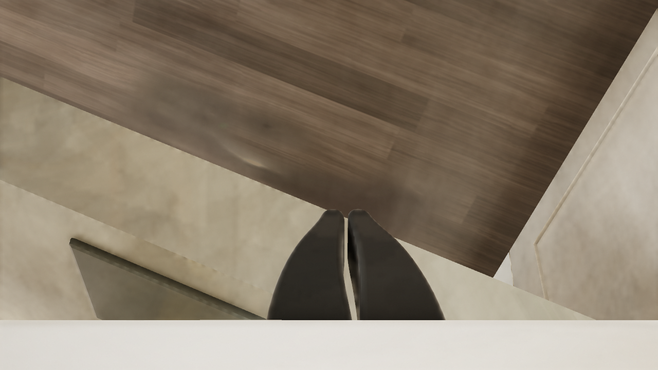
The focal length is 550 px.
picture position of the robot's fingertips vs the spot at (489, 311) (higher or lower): higher
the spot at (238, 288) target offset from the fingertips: left by 4.8 cm, down by 4.2 cm and forward by 4.4 cm
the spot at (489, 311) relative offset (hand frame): right by 7.4 cm, down by 5.6 cm and forward by 4.9 cm
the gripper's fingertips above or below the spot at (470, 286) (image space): above
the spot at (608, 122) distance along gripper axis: 34.1 cm
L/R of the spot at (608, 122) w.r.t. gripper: right
